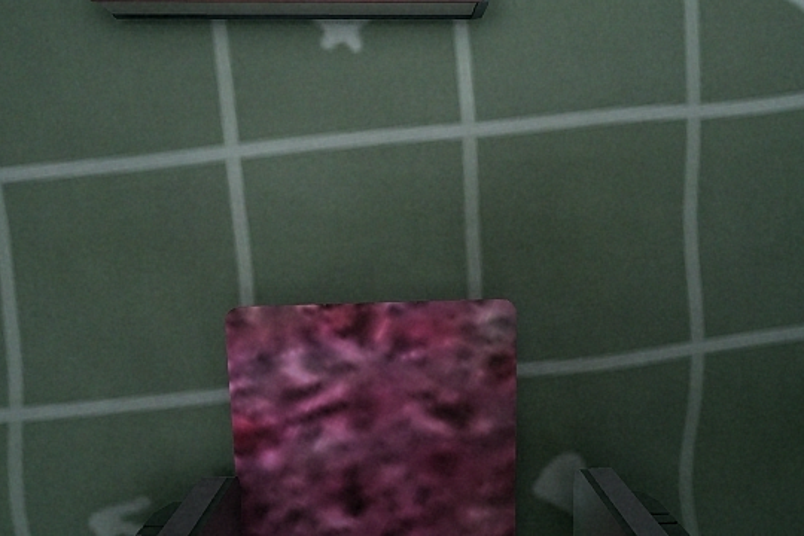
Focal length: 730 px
(1) In gripper-forward terms, how far away is the surface at (760, 26) from the tips in cm?
Solution: 0.5 cm
(2) In gripper-forward terms, how far away is the surface at (673, 419) from the tips in cm?
Solution: 0.5 cm
(3) In the wrist camera image, what side-to-side and up-down translation aligns the tool tip with the surface at (760, 26)?
A: right: 7.2 cm and up: 10.0 cm
B: left: 7.2 cm and down: 10.0 cm
C: left: 7.2 cm and up: 10.0 cm
D: right: 7.2 cm and down: 10.0 cm
Solution: A
(4) wrist cam: the surface at (673, 419) above or below the jaws' center line, how far
(in cm)
Solution: up: 1.9 cm
(5) quick check: the surface at (673, 419) left or right of the tool tip
A: left
B: right
Solution: B
